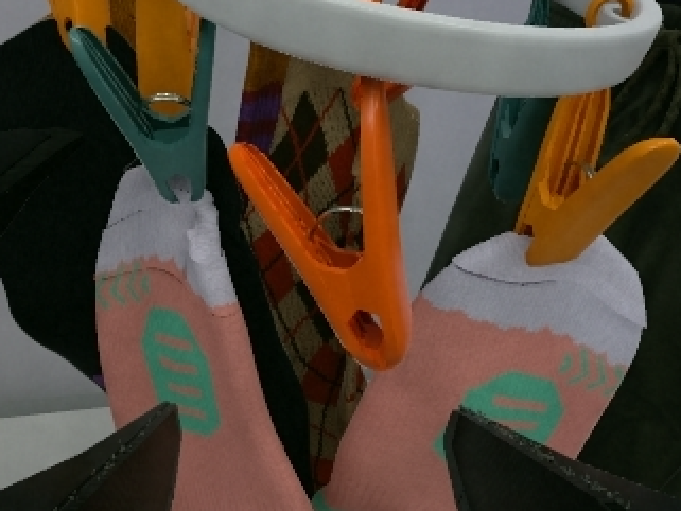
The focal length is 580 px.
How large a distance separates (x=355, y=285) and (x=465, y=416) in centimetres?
3.3

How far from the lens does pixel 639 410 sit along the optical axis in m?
0.324

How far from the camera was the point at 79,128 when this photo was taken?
24.4 centimetres

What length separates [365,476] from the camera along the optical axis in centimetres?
22.4

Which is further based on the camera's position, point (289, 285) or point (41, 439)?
point (41, 439)

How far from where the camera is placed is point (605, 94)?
16.0 centimetres

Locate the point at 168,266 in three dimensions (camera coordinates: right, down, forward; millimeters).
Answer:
(-56, 3, 180)

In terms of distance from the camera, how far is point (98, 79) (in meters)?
0.135

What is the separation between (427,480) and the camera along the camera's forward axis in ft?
0.720

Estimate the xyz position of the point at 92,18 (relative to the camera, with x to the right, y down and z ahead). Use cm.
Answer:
(-9.8, -9.4, 21.8)

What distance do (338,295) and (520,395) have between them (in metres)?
0.105

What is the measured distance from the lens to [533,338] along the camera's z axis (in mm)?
190

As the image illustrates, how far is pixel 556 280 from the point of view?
0.592ft

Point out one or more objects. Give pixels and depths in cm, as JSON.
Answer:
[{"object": "white clip hanger", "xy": [166, 128], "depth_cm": 16.3}]

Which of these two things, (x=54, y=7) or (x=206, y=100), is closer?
(x=206, y=100)

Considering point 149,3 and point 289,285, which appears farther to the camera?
point 289,285

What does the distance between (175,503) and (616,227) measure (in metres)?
0.276

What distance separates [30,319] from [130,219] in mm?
160
